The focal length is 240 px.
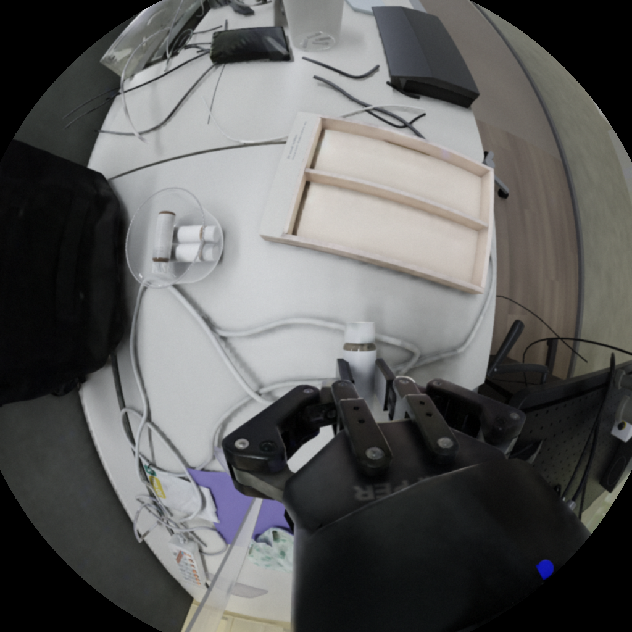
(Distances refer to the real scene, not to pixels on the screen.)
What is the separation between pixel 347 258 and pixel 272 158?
17.1 cm

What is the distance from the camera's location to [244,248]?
28.6 cm

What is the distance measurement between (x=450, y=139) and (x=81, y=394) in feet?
2.713

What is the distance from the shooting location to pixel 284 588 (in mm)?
371

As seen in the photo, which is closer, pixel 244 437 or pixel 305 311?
pixel 244 437

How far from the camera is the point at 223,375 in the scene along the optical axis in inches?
11.94

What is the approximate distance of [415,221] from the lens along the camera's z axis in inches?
10.58

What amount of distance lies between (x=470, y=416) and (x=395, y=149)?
32.0 centimetres

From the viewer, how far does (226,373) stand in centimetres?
30.3

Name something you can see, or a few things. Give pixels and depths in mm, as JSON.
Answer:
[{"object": "wooden tray", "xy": [417, 229], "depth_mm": 269}, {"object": "cable", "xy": [466, 344], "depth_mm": 279}, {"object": "dark grey box", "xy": [429, 69], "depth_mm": 195}]

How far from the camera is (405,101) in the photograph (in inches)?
10.00

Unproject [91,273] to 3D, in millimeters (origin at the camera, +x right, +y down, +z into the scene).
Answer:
(-313, -59, 230)

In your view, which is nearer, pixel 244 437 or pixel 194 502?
pixel 244 437

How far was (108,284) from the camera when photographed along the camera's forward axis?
259mm

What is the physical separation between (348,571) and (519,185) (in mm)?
1665

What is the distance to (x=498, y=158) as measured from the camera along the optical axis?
893mm

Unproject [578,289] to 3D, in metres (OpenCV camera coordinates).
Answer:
(1.777, -0.182, 0.933)
